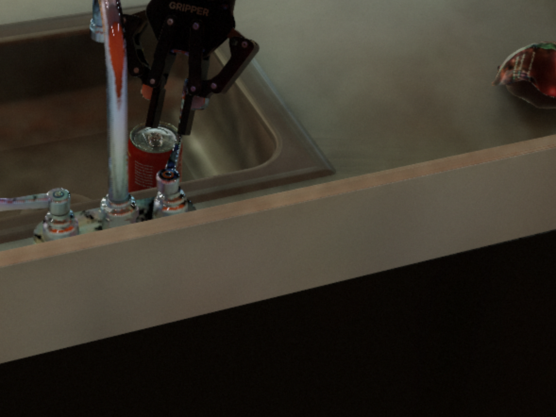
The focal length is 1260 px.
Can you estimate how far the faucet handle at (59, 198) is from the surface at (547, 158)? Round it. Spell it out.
Forty-four centimetres.
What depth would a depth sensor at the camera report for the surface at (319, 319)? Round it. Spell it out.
One hundred sixteen centimetres.
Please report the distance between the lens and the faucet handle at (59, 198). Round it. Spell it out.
One hundred nine centimetres.
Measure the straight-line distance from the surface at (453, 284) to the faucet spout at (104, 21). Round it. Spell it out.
Forty-three centimetres.
